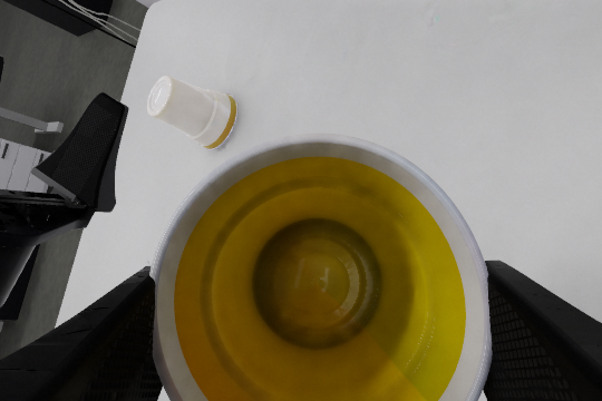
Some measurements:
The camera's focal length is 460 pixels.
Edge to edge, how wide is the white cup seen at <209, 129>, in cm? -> 5.4 cm.
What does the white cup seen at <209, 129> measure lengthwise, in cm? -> 9.7 cm.
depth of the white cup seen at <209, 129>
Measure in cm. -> 52.0 cm.
